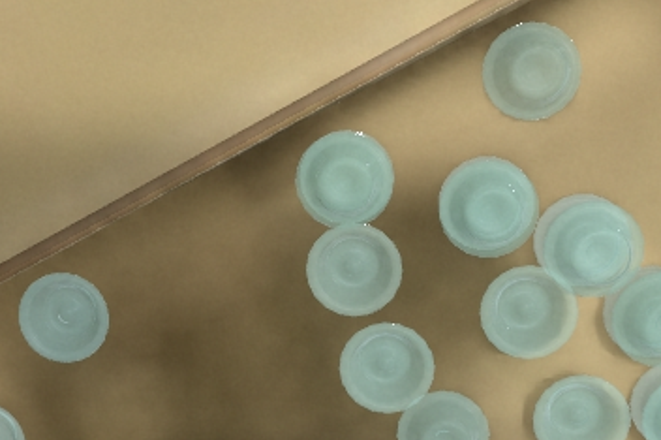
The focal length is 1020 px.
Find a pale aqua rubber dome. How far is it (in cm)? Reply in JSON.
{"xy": [53, 309], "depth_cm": 15.4}
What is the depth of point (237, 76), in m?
0.107
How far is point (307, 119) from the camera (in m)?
0.148
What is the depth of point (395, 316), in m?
0.152
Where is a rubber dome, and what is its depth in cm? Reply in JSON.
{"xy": [500, 202], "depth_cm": 13.6}
